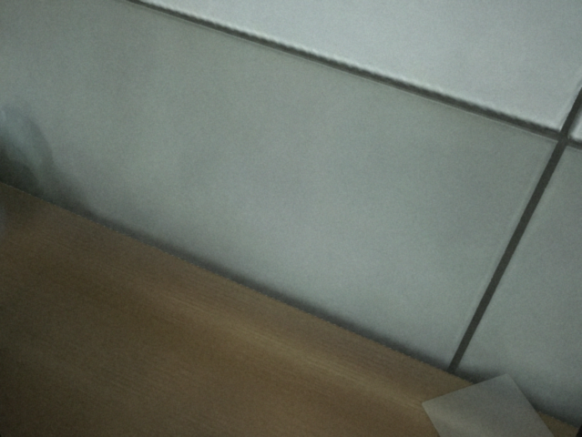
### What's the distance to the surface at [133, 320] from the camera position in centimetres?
~52.6 cm

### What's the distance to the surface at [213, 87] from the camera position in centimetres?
~50.1 cm

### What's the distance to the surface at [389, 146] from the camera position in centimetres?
~45.9 cm

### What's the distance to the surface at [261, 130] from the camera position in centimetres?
~50.5 cm

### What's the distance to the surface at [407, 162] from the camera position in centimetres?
~46.0 cm

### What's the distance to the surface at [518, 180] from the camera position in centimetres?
~42.9 cm

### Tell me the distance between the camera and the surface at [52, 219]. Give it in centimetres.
~61.2 cm

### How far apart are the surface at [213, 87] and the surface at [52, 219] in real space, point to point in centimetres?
~24.0 cm

